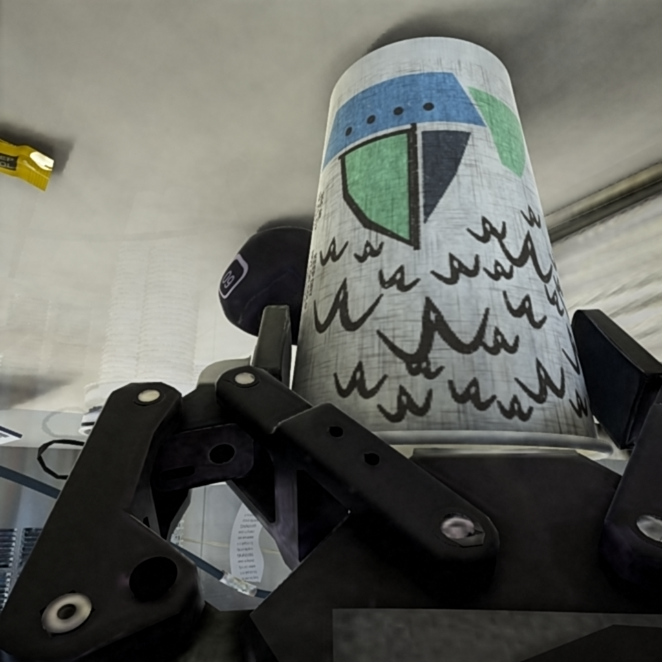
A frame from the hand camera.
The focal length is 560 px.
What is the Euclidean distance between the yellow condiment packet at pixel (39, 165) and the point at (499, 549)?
Going straight from the yellow condiment packet at pixel (39, 165) to the point at (499, 549) covers 0.222 metres.
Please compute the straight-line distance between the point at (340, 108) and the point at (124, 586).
As the crow flies, the point at (340, 108) to the point at (124, 586) is 0.140 metres.
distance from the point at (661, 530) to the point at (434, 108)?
The direct distance between the point at (661, 530) and the point at (434, 108) works out to 0.113 metres.
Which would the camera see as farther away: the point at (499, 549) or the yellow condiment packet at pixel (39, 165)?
Of the point at (499, 549) and the yellow condiment packet at pixel (39, 165), the camera is farther from the yellow condiment packet at pixel (39, 165).
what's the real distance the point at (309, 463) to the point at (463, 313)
A string stretched from the point at (309, 463) to the point at (463, 313) would measure 0.054 metres.
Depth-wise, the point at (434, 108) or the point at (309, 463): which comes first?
Of the point at (434, 108) and the point at (309, 463), nearest the camera position is the point at (309, 463).
